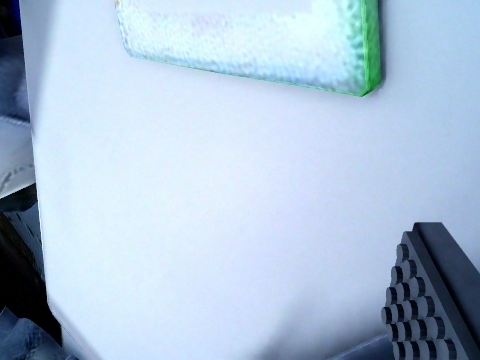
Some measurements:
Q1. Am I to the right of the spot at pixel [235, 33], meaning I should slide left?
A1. no

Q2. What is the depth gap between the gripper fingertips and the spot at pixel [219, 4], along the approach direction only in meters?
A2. 0.24 m

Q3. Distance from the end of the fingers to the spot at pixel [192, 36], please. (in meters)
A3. 0.26 m

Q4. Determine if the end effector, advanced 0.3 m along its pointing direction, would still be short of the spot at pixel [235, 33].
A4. no

